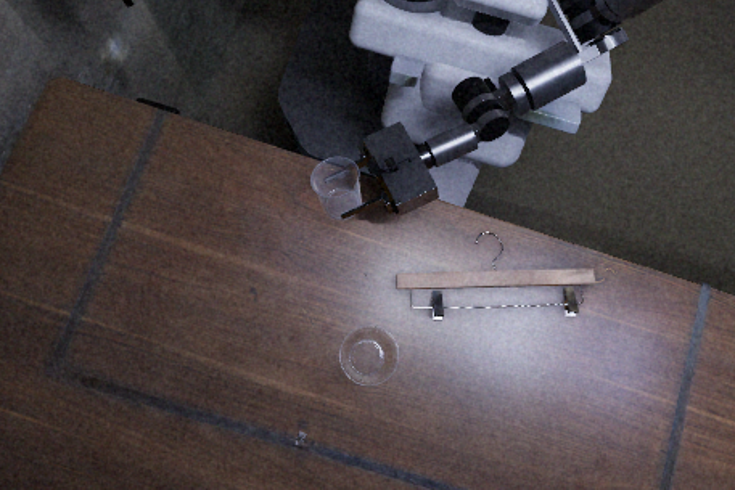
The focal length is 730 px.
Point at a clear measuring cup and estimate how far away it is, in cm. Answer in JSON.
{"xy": [332, 203], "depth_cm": 118.7}
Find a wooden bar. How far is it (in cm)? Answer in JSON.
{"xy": [454, 281], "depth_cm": 128.7}
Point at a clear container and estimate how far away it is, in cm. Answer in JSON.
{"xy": [364, 351], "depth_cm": 125.3}
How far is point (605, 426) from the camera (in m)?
1.25
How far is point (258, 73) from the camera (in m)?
2.31
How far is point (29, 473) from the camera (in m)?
1.17
